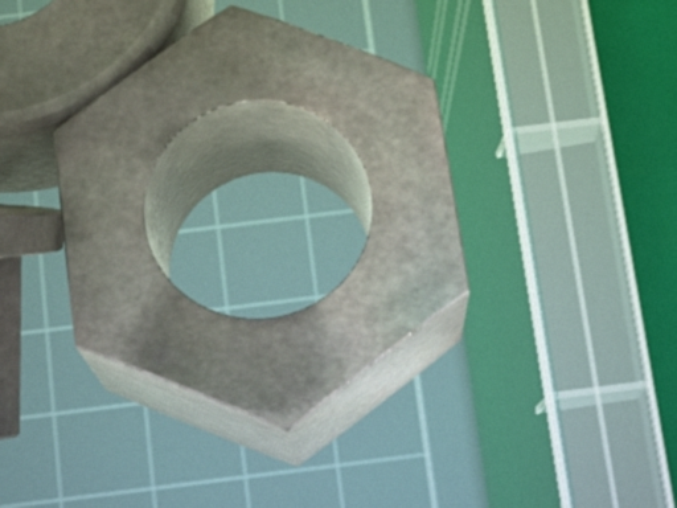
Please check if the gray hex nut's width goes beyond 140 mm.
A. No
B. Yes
A
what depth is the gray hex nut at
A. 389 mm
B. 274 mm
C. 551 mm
A
